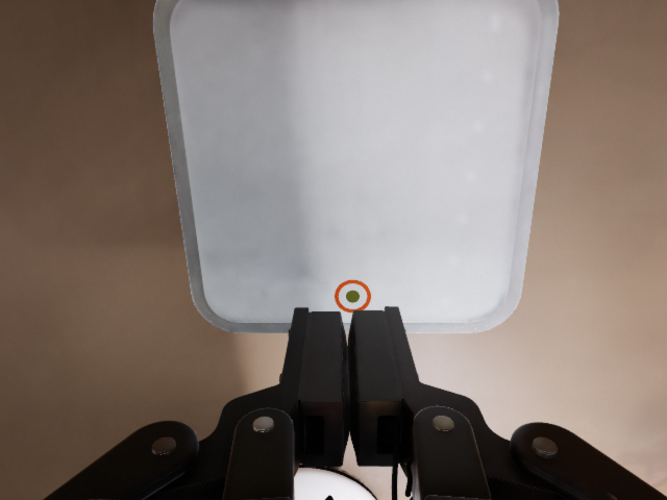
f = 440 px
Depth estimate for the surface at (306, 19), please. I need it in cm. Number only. 15.9
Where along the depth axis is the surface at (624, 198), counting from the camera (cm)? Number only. 29.5
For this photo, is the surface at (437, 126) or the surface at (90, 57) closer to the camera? surface at (437, 126)
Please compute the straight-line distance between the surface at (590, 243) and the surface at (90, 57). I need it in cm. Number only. 35.2
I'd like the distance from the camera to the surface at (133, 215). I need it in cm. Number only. 31.1
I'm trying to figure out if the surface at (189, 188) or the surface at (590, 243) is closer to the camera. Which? surface at (189, 188)
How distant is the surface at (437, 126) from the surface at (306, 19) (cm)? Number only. 6.2
